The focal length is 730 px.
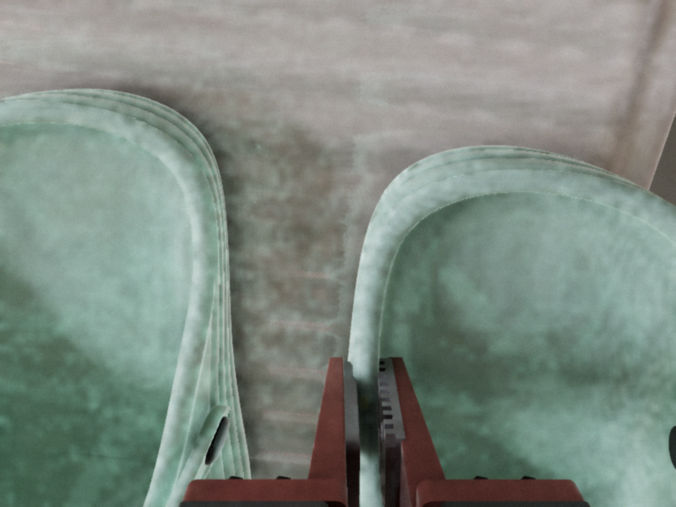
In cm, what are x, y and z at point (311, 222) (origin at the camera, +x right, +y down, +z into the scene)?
(-0.9, -1.0, 23.0)

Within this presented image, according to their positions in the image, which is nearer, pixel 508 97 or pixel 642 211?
pixel 642 211

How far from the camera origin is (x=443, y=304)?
0.642 feet

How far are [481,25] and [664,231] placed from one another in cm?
7.5

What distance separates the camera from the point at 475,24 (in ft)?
0.65

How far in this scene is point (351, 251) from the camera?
0.23 metres

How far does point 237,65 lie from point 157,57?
0.074 ft

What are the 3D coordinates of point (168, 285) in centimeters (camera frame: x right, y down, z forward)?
(-5.1, 1.0, 22.0)

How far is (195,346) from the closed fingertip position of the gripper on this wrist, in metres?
0.05

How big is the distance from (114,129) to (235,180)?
4.7 cm

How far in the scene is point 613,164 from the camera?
21.8cm

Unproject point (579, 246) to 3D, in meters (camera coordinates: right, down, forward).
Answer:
(0.061, -0.002, 0.185)

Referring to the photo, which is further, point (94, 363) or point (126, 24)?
point (94, 363)

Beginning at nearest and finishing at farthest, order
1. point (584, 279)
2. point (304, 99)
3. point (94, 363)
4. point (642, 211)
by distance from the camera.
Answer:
1. point (642, 211)
2. point (584, 279)
3. point (304, 99)
4. point (94, 363)

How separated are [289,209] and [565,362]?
0.09 meters

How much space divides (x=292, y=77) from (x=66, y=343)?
112 mm

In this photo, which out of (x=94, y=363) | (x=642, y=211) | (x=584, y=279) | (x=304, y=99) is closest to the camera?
(x=642, y=211)

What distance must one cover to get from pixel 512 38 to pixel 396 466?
4.77 inches

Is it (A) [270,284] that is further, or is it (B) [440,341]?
(A) [270,284]

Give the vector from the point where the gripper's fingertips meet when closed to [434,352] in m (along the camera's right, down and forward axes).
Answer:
(0.020, -0.009, 0.012)

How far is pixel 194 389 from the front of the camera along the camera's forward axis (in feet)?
0.66

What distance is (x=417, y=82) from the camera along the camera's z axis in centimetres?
20.6

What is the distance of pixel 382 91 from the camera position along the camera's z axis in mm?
209

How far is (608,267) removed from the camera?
18.7 centimetres

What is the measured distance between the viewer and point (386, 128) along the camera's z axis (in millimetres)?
213

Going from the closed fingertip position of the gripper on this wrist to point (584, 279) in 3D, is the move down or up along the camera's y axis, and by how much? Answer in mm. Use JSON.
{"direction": "up", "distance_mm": 30}

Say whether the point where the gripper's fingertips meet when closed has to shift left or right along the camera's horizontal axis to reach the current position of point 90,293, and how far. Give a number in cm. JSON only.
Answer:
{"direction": "left", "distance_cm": 8.3}
